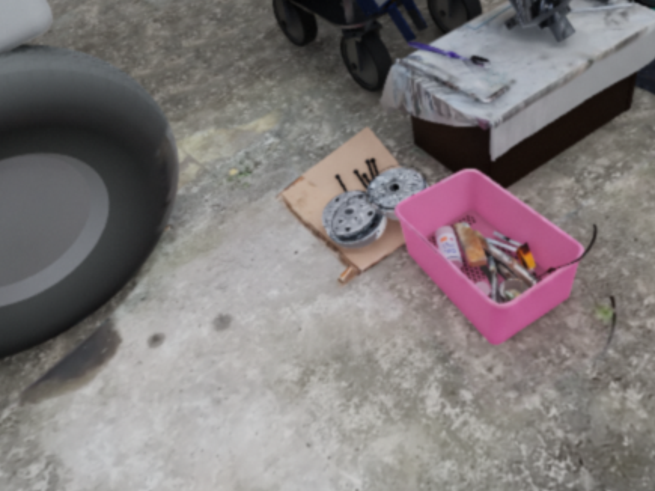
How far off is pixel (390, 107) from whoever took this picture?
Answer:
About 1.65m
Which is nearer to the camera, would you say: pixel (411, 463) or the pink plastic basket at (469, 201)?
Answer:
Pixel (411, 463)
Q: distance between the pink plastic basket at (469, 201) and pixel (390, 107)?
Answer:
About 0.32m
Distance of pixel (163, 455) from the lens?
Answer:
About 1.27m
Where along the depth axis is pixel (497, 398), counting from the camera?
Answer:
About 1.23m
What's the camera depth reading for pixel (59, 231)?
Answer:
About 1.31m
